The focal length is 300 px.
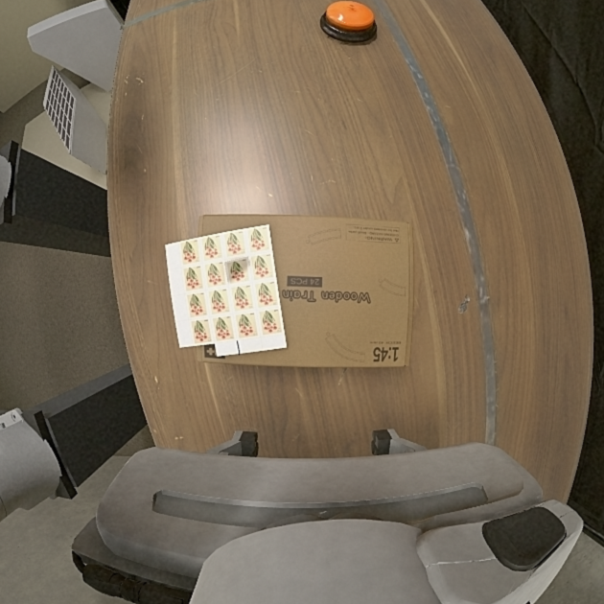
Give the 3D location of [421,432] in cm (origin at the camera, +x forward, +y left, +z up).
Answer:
(34.9, -15.9, -17.4)

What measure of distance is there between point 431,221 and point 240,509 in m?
0.35

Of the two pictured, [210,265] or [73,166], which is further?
[73,166]

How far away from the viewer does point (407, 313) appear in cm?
26.8

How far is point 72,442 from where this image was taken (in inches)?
15.34

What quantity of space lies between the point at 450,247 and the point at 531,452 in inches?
15.02

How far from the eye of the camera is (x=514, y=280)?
34.0 centimetres

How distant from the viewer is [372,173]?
333 millimetres

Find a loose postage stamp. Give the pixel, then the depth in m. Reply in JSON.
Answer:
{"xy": [236, 269], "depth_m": 0.259}

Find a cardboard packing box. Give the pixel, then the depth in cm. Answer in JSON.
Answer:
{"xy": [342, 323], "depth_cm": 26.9}

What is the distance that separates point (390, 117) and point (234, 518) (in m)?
0.43

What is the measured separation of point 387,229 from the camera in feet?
0.87

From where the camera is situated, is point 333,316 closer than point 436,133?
Yes

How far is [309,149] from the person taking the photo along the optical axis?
0.33 metres

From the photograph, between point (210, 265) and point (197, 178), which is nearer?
point (210, 265)

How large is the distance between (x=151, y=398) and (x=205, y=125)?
1.204ft

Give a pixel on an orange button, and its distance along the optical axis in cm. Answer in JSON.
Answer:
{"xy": [343, 21], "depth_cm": 28.6}

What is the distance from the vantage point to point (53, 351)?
1.22m

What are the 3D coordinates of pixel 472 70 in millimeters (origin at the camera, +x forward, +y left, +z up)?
(324, -277, 377)

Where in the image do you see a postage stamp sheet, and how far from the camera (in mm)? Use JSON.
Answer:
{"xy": [256, 314], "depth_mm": 265}

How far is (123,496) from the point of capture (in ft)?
0.30
